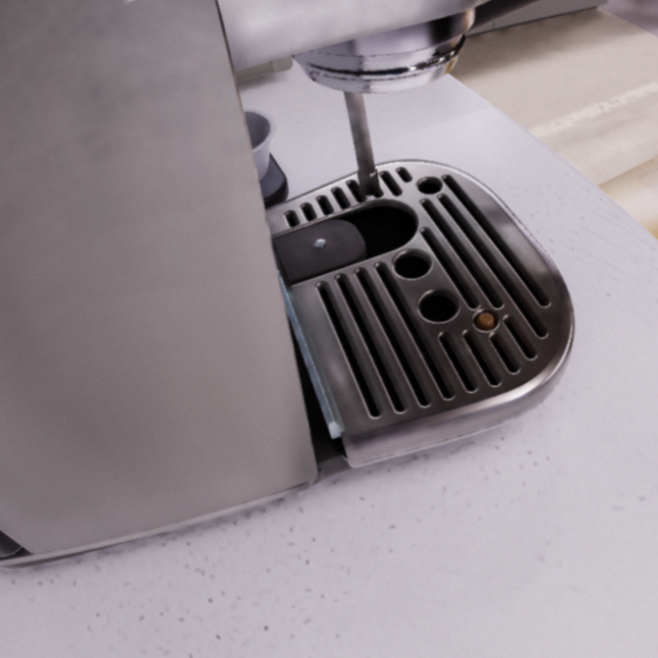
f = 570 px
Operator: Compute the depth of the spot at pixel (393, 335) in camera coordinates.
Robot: 29.0 cm
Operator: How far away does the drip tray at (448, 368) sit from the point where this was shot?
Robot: 25.8 cm
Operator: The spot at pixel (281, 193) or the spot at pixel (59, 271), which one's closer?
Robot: The spot at pixel (59, 271)
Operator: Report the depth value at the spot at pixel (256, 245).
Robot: 14.2 cm
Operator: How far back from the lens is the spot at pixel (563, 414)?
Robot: 28.8 cm
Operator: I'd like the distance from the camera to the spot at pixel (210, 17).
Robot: 9.7 cm
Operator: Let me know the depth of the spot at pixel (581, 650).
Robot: 21.3 cm
